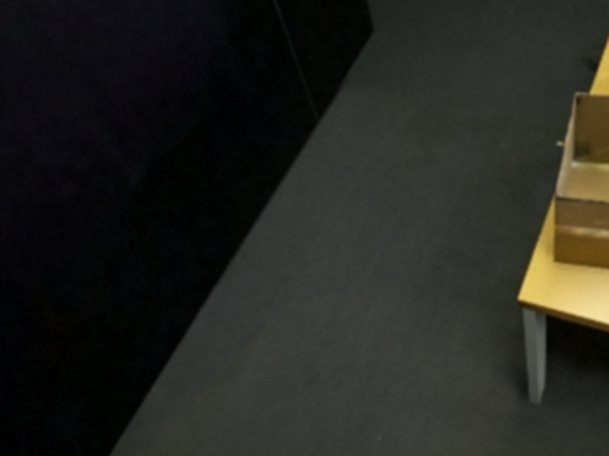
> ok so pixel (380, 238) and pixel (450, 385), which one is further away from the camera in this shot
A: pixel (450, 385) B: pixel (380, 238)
B: pixel (380, 238)
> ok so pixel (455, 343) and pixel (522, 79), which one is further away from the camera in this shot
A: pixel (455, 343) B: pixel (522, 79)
B: pixel (522, 79)
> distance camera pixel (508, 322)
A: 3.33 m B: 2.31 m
B: 2.31 m
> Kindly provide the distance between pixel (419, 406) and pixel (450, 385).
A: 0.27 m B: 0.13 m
B: 0.13 m
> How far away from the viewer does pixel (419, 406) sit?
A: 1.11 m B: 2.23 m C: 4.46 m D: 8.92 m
B: 2.23 m
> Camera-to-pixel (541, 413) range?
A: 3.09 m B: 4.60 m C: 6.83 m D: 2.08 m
D: 2.08 m
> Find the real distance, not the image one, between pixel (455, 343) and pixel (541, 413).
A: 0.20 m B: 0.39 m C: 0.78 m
B: 0.39 m
